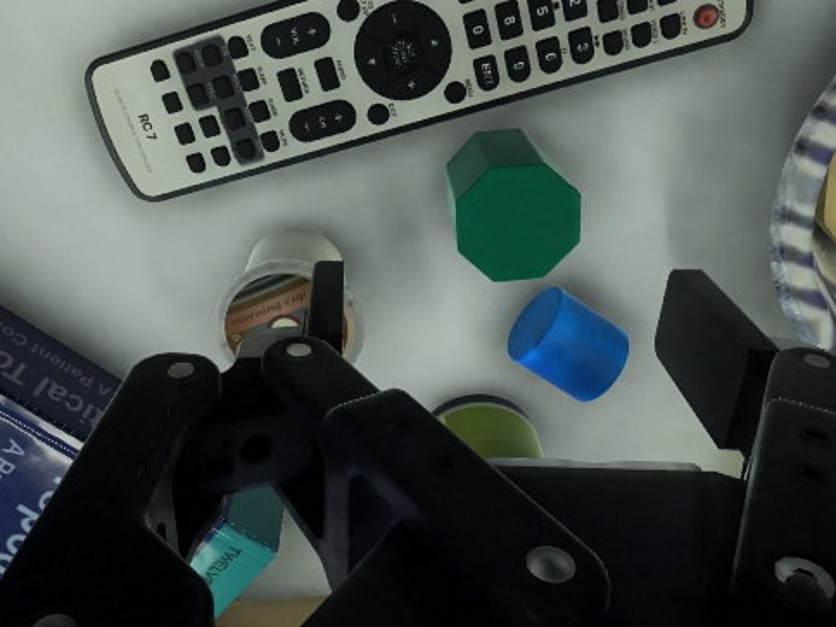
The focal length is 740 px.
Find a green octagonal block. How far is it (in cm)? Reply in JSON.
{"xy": [515, 178], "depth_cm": 22.4}
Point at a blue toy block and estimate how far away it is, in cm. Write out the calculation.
Location: (591, 363)
Opposite edges: (520, 313), (618, 377)
Size in pixels = √((618 − 520)² + (377 − 313)²) = 117 px
True size ≈ 4.2 cm
Depth = focal length × true size ÷ size in pixels = 740 × 4.2 ÷ 117 = 26.6 cm
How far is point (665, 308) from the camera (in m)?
0.165
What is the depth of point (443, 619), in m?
0.077
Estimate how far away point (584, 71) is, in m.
0.230
